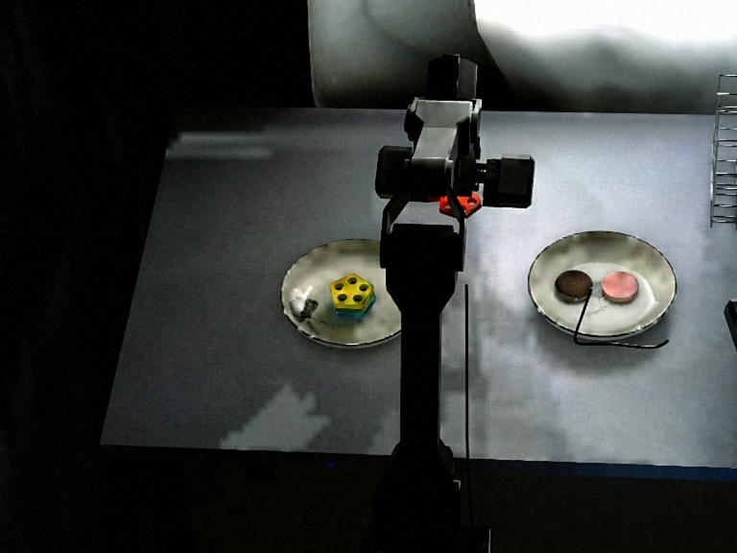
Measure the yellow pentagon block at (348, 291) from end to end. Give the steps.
Physical span ≈ 5.3 cm
Opposite edges: (330, 291), (374, 291)
Span in pixels = 374 − 330 = 44 px
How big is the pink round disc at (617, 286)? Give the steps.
Physical span ≈ 4.5 cm
Opposite edges: (601, 286), (638, 286)
Span in pixels = 638 − 601 = 37 px
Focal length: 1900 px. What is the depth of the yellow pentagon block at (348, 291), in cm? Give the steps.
Distance = focal length × physical span / span in pixels = 1900 × 5.3 / 44 = 228.9 cm
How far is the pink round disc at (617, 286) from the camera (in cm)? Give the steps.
Distance = focal length × physical span / span in pixels = 1900 × 4.5 / 37 = 231.1 cm
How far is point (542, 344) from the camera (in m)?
2.27
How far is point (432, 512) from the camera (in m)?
1.95
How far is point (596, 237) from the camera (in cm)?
234.7
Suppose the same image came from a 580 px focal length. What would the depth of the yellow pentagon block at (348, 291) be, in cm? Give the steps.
Distance = focal length × physical span / span in pixels = 580 × 5.3 / 44 = 69.9 cm
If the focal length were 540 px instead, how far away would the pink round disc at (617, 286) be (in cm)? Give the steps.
Distance = focal length × physical span / span in pixels = 540 × 4.5 / 37 = 65.7 cm
